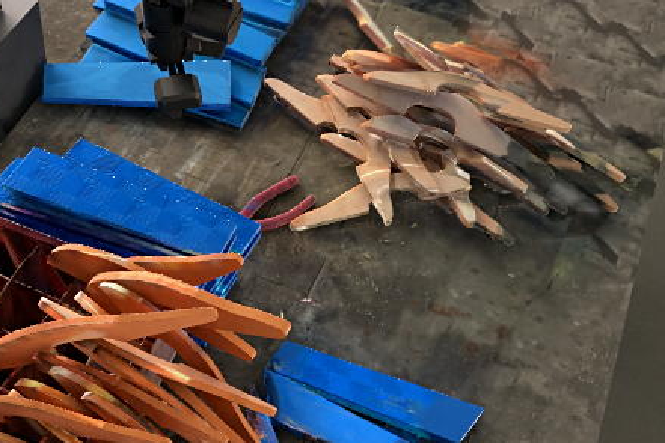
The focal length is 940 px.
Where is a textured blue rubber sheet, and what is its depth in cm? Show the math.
Position in the image: (65, 187)
Opposite edges: (13, 171), (232, 244)
Apparent size = sqrt((232 - 13)**2 + (244 - 171)**2) = 231 px
Physical size ~ 29.7 cm
Distance = focal length * physical size / apparent size = 940 * 29.7 / 231 = 120.9 cm
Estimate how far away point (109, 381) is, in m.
1.01
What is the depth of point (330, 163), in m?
1.45
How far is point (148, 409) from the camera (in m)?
1.00
